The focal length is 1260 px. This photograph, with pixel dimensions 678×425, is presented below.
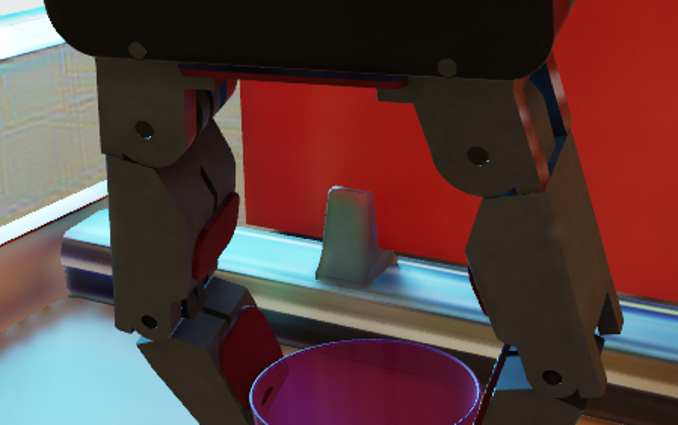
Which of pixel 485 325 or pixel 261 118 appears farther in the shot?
pixel 261 118

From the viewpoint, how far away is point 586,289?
36.1 centimetres

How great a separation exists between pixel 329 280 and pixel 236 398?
1.860 ft

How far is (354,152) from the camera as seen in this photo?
3.206 feet

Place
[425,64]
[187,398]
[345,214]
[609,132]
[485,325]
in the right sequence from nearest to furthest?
1. [425,64]
2. [187,398]
3. [609,132]
4. [485,325]
5. [345,214]

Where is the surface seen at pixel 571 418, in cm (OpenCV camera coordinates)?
(7.0, 6.2, 37.7)

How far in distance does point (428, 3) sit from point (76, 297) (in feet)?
2.839

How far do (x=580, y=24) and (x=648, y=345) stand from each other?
0.227 metres

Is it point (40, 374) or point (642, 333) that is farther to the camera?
point (40, 374)

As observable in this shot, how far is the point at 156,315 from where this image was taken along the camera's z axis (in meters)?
0.414

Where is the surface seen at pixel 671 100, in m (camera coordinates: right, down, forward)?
(0.222, -0.075, 0.837)

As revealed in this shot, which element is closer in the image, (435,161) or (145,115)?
(435,161)

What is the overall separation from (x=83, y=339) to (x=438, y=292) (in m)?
0.296

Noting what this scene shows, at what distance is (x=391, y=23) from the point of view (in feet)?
1.039

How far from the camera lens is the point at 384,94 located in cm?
33.2

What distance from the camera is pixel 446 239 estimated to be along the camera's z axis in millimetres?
960

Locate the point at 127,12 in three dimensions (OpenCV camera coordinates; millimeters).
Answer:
(-57, -54, 345)

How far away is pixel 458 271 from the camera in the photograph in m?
1.009

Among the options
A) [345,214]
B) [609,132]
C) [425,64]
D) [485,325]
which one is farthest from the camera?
[345,214]

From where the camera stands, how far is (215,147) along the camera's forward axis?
404 mm

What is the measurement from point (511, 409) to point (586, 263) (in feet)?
0.175

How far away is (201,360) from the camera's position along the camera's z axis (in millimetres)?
421

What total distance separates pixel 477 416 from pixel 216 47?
142 mm
